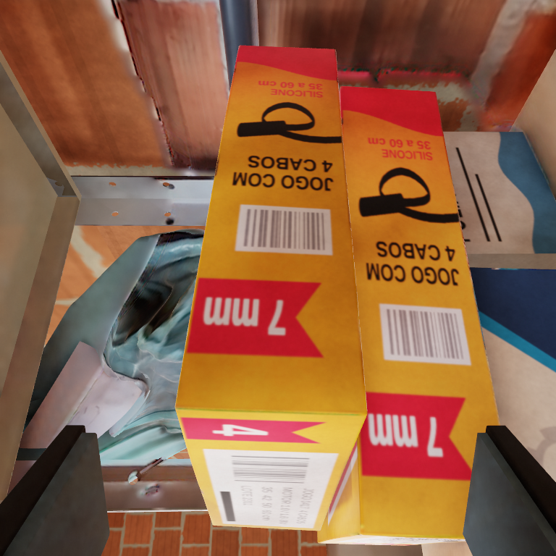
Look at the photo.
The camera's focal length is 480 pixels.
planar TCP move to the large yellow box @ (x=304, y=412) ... 0.2 inches right; 0.1 inches up
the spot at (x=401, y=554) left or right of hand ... right
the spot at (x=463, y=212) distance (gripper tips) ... 9.9 inches
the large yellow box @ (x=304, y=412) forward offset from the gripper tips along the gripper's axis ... 1.0 inches
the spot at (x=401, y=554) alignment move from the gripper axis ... 3.2 inches right; 7.6 inches down
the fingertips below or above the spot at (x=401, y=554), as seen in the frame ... above
